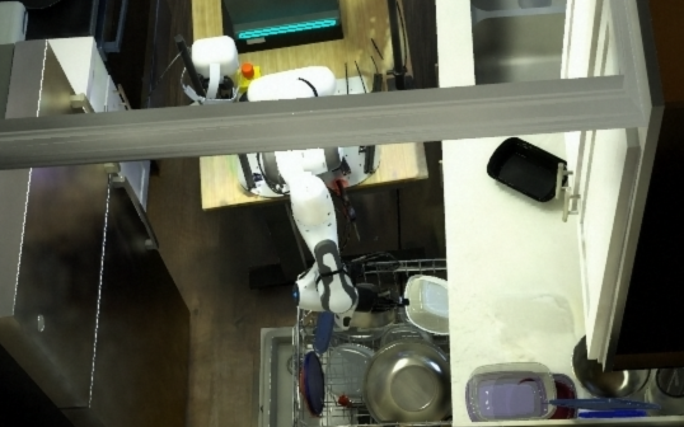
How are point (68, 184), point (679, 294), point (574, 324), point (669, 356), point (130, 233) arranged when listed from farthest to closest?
point (130, 233), point (574, 324), point (68, 184), point (669, 356), point (679, 294)

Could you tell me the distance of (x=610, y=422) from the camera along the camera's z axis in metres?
3.07

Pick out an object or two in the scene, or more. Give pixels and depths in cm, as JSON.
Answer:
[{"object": "cabinet door", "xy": [609, 158], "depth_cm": 229.9}, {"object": "dark blue round lid", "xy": [317, 379], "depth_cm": 365.5}, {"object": "fridge door", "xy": [125, 417], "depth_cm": 345.5}, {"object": "large kitchen appliance", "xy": [45, 203], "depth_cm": 288.8}, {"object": "clear plastic container", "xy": [504, 400], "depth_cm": 320.8}]

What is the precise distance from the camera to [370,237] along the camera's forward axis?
4557 mm

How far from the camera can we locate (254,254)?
15.011ft

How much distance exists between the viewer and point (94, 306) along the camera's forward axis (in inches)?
127.24

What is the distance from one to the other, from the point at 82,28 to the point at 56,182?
3.740ft

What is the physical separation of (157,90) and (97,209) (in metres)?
1.53

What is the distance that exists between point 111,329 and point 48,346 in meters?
0.53

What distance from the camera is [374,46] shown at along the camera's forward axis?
4.01m

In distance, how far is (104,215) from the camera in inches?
133.26

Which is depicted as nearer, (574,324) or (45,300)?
(45,300)

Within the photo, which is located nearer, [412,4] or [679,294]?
[679,294]

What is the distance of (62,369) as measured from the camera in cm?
293.8

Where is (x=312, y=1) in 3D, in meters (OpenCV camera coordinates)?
(-0.094, -0.667, 3.882)

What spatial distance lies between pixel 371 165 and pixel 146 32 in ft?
4.38

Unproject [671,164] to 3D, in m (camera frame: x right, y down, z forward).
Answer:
(0.544, -0.081, 2.044)

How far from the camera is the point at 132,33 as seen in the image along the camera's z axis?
4446mm
